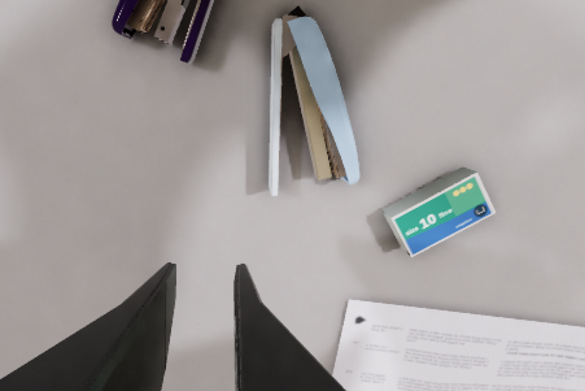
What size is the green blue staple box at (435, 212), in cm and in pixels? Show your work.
True size ≈ 5.4 cm
Edges: (394, 234), (484, 187)
Size in pixels = √((484 − 394)² + (234 − 187)²) = 102 px
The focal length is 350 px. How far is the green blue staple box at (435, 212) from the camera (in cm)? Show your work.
Distance from the camera = focal length × true size / size in pixels = 350 × 5.4 / 102 = 18.5 cm
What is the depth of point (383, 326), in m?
0.217
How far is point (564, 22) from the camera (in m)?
0.188
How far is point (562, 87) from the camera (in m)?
0.195
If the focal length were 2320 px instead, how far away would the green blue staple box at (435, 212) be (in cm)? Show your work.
Distance from the camera = focal length × true size / size in pixels = 2320 × 5.4 / 102 = 122.8 cm
